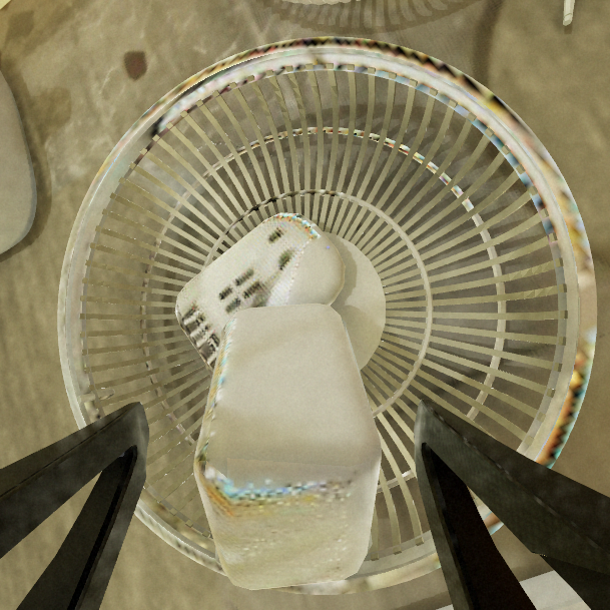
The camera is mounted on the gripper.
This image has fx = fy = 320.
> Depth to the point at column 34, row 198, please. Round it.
23 cm
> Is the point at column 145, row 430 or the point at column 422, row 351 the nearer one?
the point at column 145, row 430
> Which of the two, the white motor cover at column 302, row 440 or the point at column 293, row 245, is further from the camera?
the point at column 293, row 245
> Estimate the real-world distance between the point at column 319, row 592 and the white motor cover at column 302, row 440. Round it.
7 cm
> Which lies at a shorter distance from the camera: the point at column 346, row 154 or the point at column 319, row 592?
the point at column 319, row 592
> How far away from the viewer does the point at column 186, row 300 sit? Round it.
17 cm
